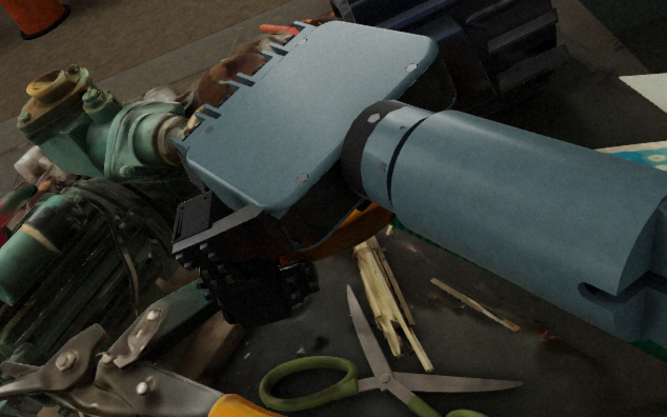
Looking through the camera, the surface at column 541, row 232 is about 17cm away.
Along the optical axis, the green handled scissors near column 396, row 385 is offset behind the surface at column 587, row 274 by 31cm.
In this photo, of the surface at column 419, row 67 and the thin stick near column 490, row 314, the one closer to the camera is the surface at column 419, row 67.
